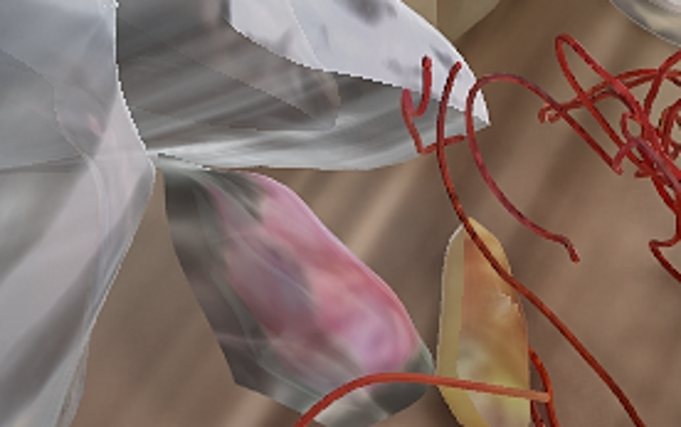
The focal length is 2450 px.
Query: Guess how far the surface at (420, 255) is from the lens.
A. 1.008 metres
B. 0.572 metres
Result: B. 0.572 metres
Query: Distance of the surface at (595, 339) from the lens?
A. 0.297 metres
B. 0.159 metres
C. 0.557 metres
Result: C. 0.557 metres
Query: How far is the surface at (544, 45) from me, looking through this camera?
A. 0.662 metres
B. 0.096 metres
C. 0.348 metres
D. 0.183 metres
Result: A. 0.662 metres
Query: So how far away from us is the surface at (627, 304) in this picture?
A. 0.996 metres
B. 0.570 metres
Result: B. 0.570 metres
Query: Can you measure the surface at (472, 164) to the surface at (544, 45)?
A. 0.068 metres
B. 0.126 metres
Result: A. 0.068 metres
